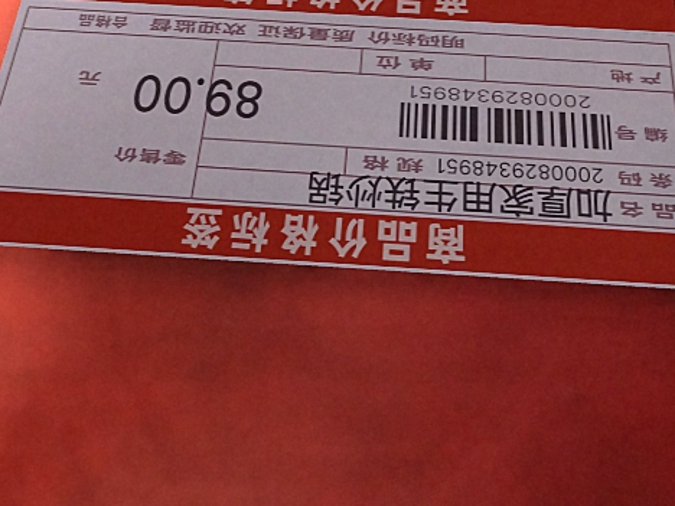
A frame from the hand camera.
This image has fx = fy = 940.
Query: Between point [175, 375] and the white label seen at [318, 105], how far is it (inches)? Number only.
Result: 1.5
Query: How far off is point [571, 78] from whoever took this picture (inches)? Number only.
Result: 4.9
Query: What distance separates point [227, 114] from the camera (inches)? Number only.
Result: 4.9
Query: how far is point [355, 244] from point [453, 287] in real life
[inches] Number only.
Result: 0.6
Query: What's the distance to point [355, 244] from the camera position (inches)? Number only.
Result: 4.6
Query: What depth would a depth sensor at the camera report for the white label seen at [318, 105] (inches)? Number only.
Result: 4.9
